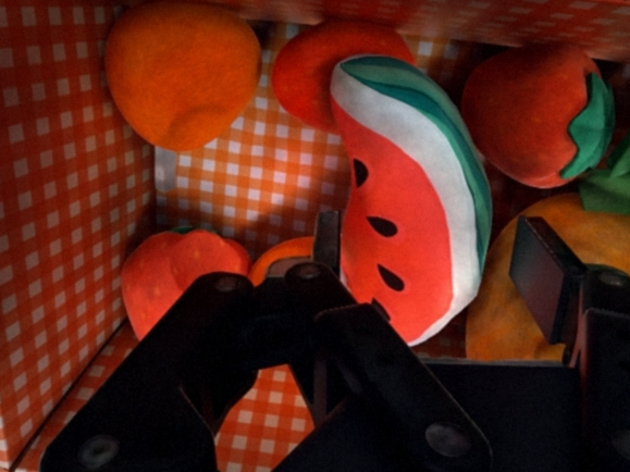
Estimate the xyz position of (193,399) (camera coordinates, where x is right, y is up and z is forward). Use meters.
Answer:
(-0.023, -0.031, 0.102)

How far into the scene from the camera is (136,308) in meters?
0.208

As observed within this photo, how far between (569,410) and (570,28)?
0.105m

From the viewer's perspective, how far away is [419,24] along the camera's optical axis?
16.5cm

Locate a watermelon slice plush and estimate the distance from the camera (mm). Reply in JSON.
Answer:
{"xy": [416, 244], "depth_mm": 178}

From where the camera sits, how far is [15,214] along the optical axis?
163 millimetres

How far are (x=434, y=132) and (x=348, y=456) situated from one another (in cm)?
10.2

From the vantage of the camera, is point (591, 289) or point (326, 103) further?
point (326, 103)

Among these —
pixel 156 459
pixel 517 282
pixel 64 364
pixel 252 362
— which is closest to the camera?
pixel 156 459

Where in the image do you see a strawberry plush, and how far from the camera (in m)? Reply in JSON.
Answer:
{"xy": [522, 103], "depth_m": 0.167}

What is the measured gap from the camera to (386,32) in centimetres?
17.9

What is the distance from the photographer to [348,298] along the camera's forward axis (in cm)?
11.1

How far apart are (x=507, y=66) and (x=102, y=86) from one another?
141mm

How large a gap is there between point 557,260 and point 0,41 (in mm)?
159

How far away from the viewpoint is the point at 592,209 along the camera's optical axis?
0.596 ft

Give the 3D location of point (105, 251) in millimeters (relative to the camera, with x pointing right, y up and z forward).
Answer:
(-83, -6, 211)

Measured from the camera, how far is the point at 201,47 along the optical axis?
166 millimetres

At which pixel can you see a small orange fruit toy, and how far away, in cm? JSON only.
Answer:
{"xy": [181, 58], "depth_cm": 16.5}

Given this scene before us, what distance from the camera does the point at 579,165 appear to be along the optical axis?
0.176m

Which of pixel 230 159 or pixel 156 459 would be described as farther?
pixel 230 159
